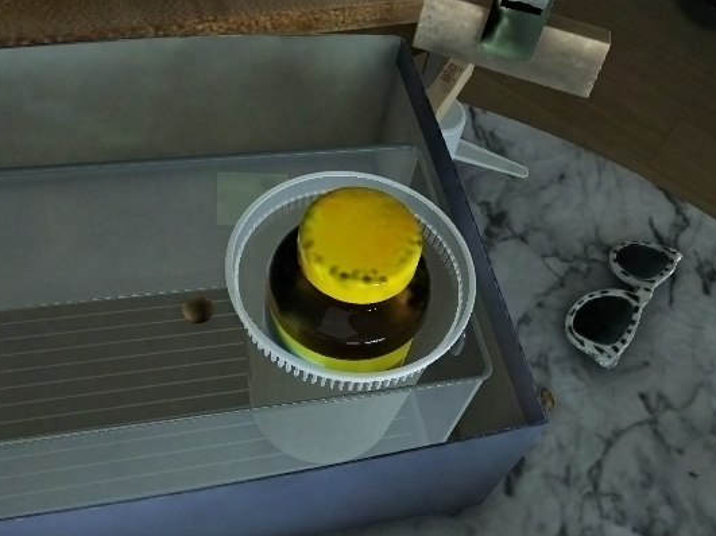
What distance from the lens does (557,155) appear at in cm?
65.1

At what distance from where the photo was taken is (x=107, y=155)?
1.846ft

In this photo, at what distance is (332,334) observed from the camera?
0.374 m

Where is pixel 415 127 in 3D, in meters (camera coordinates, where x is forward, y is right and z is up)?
(0.522, 0.036, 0.088)

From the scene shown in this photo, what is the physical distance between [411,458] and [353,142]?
28.7 centimetres

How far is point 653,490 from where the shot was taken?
0.503 metres

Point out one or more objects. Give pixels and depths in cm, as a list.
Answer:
- small plastic cup (491, 160): 61.5 cm
- sunglasses (631, 255): 58.8 cm
- wooden block (449, 32): 33.6 cm

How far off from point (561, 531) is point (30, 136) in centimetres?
40.3

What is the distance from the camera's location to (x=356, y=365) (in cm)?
38.8

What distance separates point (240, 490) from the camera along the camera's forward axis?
36.1 cm

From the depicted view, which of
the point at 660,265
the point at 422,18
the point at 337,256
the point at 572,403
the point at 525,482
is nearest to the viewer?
the point at 422,18

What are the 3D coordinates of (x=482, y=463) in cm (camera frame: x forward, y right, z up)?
(41.5, 6.1, -9.7)

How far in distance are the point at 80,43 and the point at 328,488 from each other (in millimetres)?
291

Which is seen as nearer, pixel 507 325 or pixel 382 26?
pixel 507 325

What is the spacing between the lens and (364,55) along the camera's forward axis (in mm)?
537

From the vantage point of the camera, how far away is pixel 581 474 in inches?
19.78

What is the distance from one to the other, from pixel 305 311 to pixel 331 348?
0.020m

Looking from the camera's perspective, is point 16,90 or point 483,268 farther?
point 16,90
